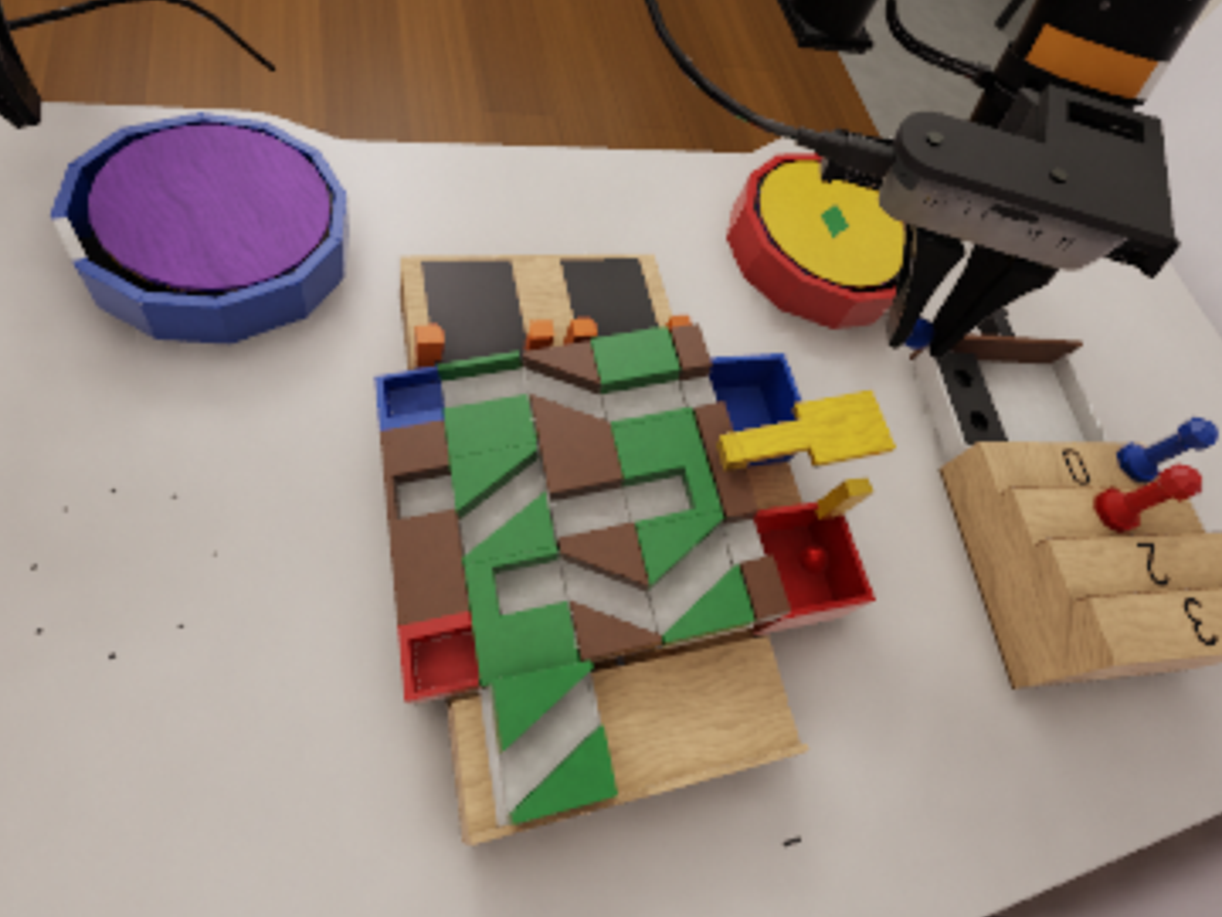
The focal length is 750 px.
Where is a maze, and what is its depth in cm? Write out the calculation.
Pixel: (476, 303)
Edges: (620, 255), (669, 791)
Size in the image = √((669 − 620)² + (791 − 255)²) = 538 px
Physical size ≈ 31.9 cm
Depth = focal length × physical size / size in the image = 750 × 31.9 / 538 = 44.5 cm
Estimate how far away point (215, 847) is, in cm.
33.3
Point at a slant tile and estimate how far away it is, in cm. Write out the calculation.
Pixel: (565, 721)
Edges: (489, 754), (603, 732)
Size in the image = √((603 − 489)² + (754 − 732)²) = 116 px
Physical size ≈ 5.3 cm
Depth = focal length × physical size / size in the image = 750 × 5.3 / 116 = 34.3 cm
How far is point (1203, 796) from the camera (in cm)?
48.0
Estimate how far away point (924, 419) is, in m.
0.57
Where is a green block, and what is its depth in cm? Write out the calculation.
Pixel: (639, 375)
Edges: (633, 333), (648, 420)
Size in the image = √((648 − 633)² + (420 − 333)²) = 88 px
Physical size ≈ 5.1 cm
Depth = focal length × physical size / size in the image = 750 × 5.1 / 88 = 43.5 cm
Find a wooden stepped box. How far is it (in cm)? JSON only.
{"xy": [1101, 596], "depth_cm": 42.8}
